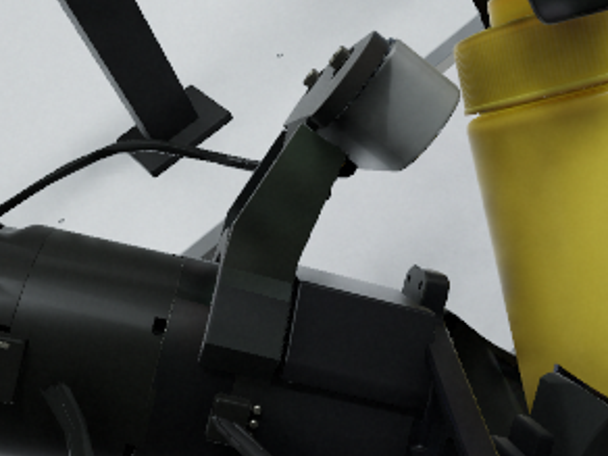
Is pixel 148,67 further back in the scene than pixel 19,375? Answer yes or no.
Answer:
yes
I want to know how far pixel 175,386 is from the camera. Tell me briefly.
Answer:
Somewhere near 0.172 metres.
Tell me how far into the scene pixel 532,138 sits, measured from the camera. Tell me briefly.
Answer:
Roughly 0.187 metres.
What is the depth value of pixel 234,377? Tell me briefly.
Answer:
Somewhere near 0.174 metres.
